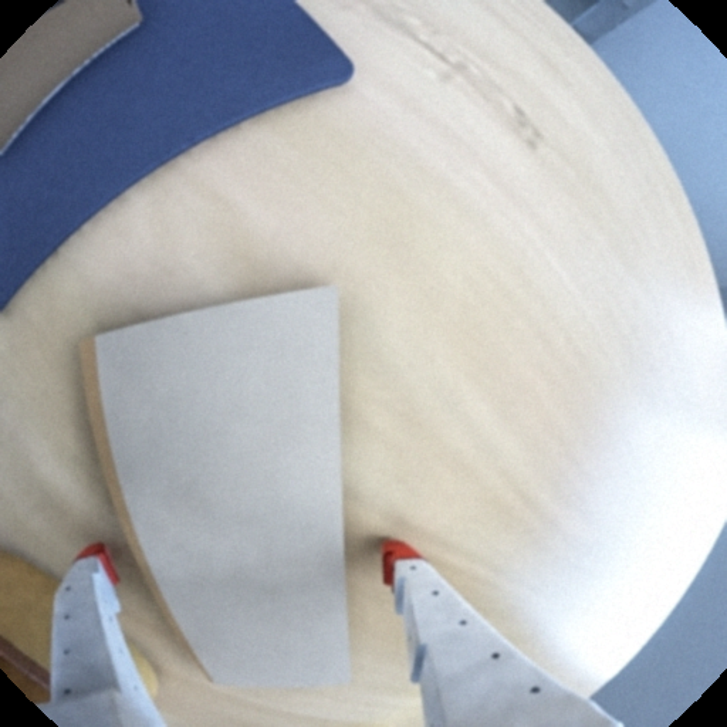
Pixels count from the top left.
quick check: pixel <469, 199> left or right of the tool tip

right

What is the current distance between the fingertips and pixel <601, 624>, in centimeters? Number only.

23

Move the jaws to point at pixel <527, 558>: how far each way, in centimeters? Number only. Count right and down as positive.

[+7, +2]

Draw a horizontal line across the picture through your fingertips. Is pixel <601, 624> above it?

no

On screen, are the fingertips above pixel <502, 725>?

yes

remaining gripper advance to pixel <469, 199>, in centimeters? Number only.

1

